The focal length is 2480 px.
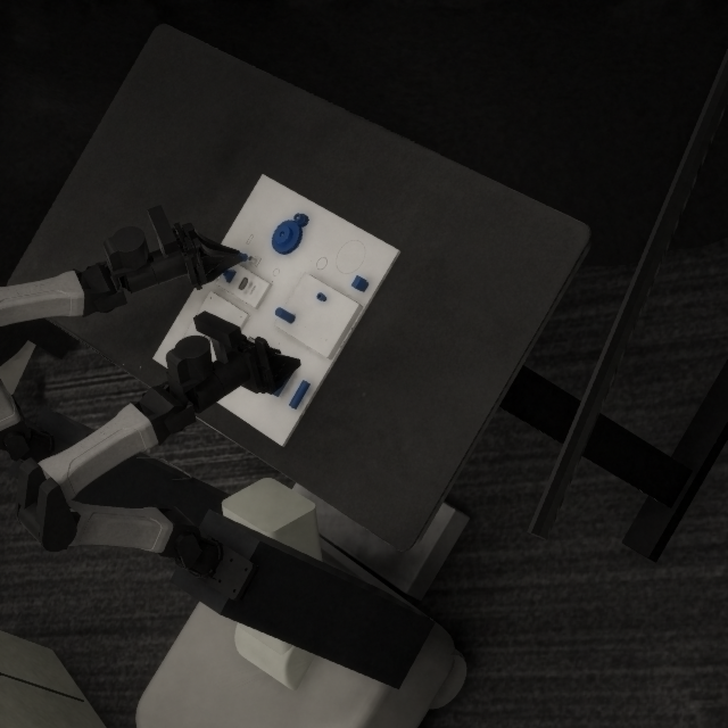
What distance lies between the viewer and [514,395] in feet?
13.529

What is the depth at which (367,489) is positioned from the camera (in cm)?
403.1

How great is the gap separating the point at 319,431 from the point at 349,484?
127mm

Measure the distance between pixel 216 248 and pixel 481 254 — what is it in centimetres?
51.1

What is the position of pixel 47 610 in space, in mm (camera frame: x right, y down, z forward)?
(-697, 542, 5453)

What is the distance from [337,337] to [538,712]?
89.2 cm

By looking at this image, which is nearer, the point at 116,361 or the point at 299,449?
the point at 299,449

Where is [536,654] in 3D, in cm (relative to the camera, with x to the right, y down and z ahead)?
(32.2, 54.4, 463.6)

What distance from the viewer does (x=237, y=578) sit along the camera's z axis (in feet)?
13.500

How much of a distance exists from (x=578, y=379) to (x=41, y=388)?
4.844 feet

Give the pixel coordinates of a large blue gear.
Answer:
(291, 230)

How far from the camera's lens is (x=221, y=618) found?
190.25 inches

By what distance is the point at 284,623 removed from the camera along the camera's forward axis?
424.8cm

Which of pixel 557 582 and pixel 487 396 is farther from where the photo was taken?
pixel 557 582

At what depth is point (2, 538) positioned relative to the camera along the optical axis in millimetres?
5617

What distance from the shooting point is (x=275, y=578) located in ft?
13.757

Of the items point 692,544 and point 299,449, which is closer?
point 299,449

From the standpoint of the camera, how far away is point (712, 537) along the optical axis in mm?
4493
